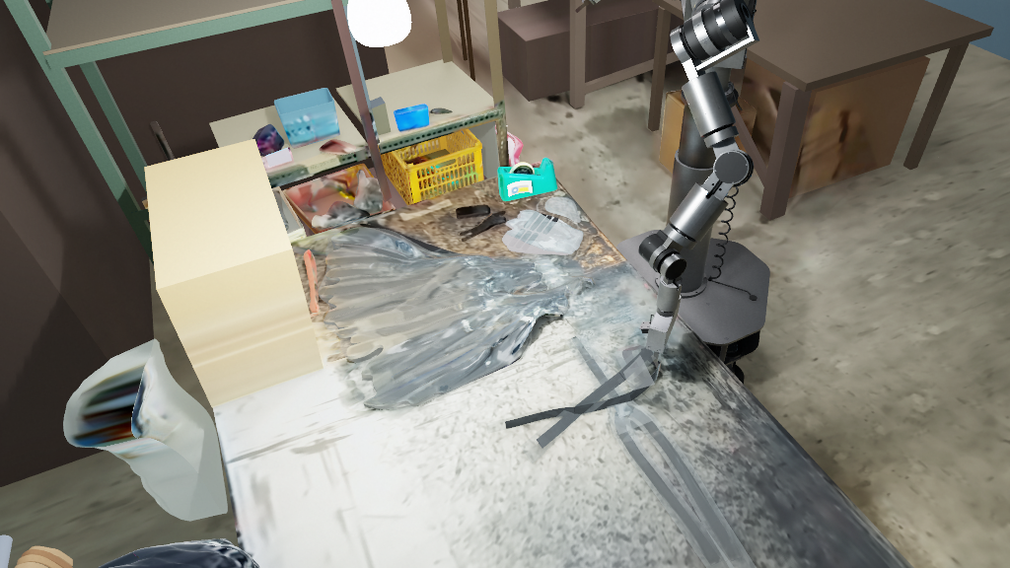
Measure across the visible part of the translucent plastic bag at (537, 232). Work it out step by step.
Actual size ≈ 22.9 cm
Opposite edges: (512, 229), (582, 238)
Size in pixels = √((582 - 512)² + (238 - 229)²) = 71 px
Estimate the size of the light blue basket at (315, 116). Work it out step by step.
Actual size ≈ 17.0 cm
Opposite edges: (282, 125), (335, 109)
Size in pixels = √((335 - 282)² + (125 - 109)²) = 55 px
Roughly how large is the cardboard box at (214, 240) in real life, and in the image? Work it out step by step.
Actual size ≈ 67.1 cm
Opposite edges: (186, 155), (264, 389)
Size in pixels = √((264 - 186)² + (389 - 155)²) = 247 px
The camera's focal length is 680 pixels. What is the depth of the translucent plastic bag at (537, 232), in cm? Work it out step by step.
Distance from the camera = focal length · actual size / size in pixels = 680 · 22.9 / 71 = 219.3 cm
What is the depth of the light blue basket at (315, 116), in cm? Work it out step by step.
Distance from the camera = focal length · actual size / size in pixels = 680 · 17.0 / 55 = 210.2 cm
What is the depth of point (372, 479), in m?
1.580
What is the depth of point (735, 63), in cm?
179.4
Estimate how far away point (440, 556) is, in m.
1.437
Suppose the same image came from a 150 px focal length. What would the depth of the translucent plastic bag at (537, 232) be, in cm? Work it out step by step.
Distance from the camera = focal length · actual size / size in pixels = 150 · 22.9 / 71 = 48.4 cm
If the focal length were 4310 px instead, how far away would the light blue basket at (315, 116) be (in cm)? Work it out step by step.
Distance from the camera = focal length · actual size / size in pixels = 4310 · 17.0 / 55 = 1332.2 cm
